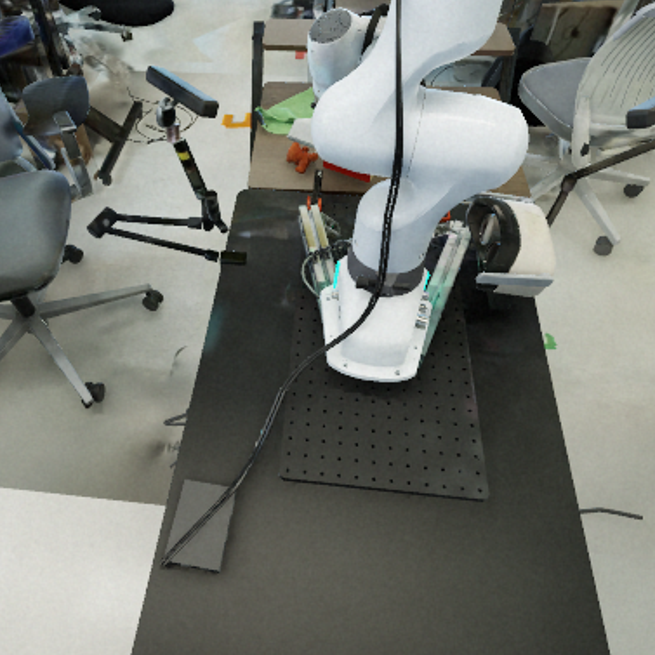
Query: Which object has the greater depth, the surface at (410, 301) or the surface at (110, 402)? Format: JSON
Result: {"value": "surface at (110, 402)"}
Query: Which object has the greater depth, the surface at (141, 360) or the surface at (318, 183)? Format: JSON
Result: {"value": "surface at (141, 360)"}
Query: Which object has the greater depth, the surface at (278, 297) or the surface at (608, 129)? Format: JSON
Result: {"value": "surface at (608, 129)"}
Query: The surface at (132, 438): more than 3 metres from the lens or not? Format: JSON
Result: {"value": false}
